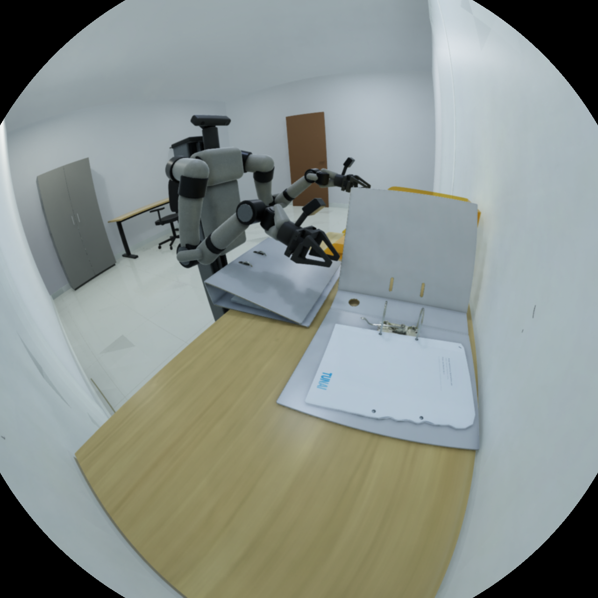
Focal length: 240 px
What distance separates the grey lever arch binder at pixel (404,391) from point (293,295)?
A. 59 centimeters B. 35 centimeters
B.
Identify the one closer to the camera: point (441,252) or the grey lever arch binder at pixel (404,391).
A. the grey lever arch binder at pixel (404,391) B. point (441,252)
A.
distance from camera to point (407,302)?
A. 23 centimeters B. 36 centimeters C. 55 centimeters D. 85 centimeters
C.
Roughly how far is point (381,375) from point (215,315) in the actual scene?
A. 99 centimeters B. 45 centimeters
A.
